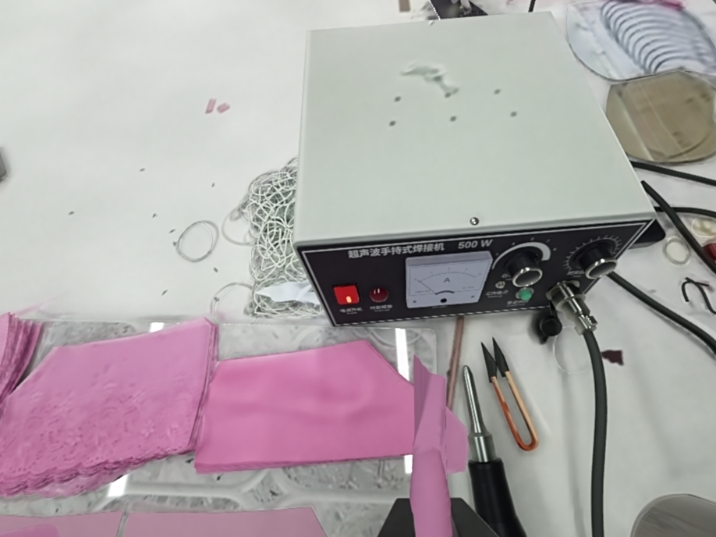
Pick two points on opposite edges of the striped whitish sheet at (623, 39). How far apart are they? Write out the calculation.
Physical size ≈ 23.8 cm
Opposite edges: (568, 39), (710, 39)
Apparent size = 710 - 568 = 142 px
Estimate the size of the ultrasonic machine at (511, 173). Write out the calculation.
Physical size ≈ 26.1 cm
Opposite edges: (298, 159), (640, 182)
Apparent size = √((640 - 298)² + (182 - 159)²) = 343 px
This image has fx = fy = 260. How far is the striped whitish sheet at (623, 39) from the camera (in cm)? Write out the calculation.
Distance from the camera = focal length · physical size / apparent size = 260 · 23.8 / 142 = 43.6 cm
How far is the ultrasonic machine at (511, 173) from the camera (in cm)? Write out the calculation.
Distance from the camera = focal length · physical size / apparent size = 260 · 26.1 / 343 = 19.8 cm
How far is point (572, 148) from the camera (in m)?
0.207
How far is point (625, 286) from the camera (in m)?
0.292
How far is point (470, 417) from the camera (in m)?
0.233
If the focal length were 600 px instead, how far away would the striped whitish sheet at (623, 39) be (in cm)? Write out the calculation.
Distance from the camera = focal length · physical size / apparent size = 600 · 23.8 / 142 = 100.6 cm
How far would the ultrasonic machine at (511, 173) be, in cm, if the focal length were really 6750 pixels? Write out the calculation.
Distance from the camera = focal length · physical size / apparent size = 6750 · 26.1 / 343 = 513.6 cm
